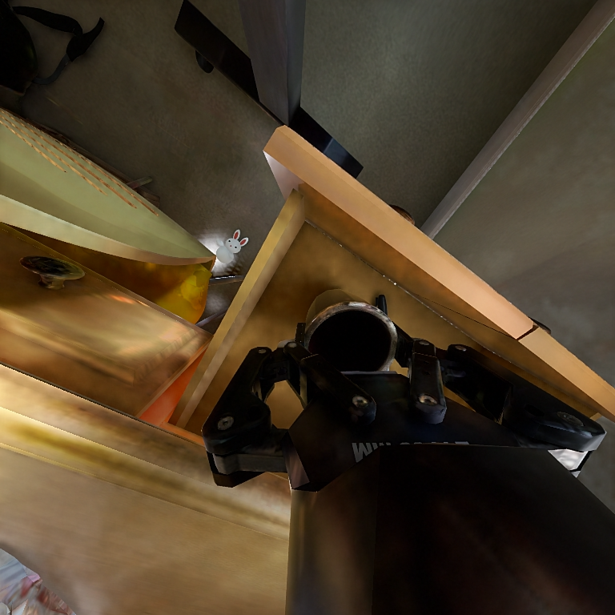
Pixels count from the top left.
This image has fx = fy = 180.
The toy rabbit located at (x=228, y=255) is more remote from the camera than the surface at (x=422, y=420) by 0.65 m.
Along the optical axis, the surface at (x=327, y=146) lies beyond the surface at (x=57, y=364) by 0.43 m.
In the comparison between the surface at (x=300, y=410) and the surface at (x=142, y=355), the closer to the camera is the surface at (x=142, y=355).
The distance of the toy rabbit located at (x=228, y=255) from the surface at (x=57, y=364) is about 0.65 m.
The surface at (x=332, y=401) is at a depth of 0.08 m.
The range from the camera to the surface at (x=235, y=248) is 0.70 m.
